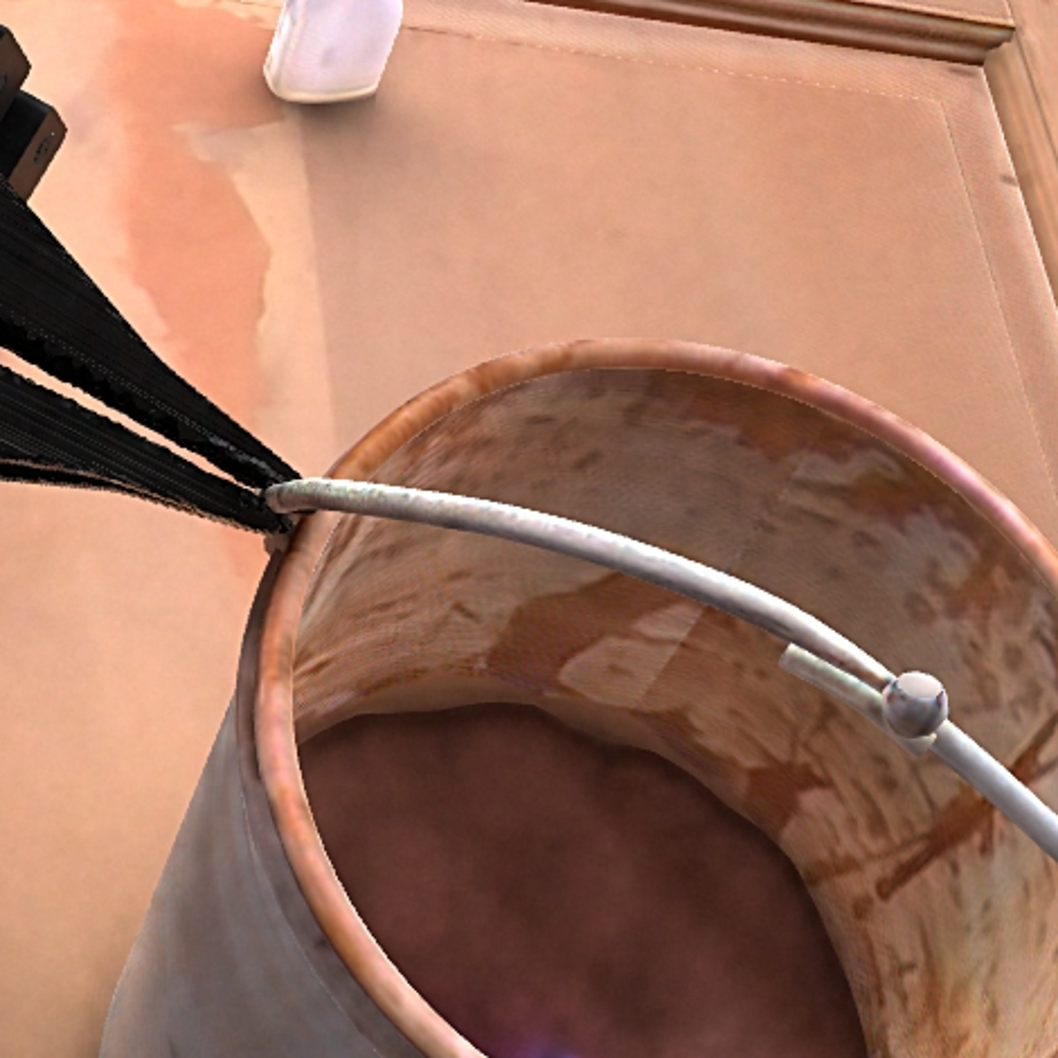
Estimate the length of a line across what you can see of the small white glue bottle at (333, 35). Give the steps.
Physical size ~ 3.5 cm
Edges: (279, 18), (389, 53)
Size in the image = sqrt((389 - 279)**2 + (53 - 18)**2) = 115 px
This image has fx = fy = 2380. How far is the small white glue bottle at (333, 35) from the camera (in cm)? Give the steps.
Distance = focal length * physical size / size in the image = 2380 * 3.5 / 115 = 72.4 cm
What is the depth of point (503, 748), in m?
0.584
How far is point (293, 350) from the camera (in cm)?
68.5
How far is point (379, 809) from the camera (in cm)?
56.4
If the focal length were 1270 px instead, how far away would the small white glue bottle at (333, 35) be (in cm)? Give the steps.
Distance = focal length * physical size / size in the image = 1270 * 3.5 / 115 = 38.7 cm
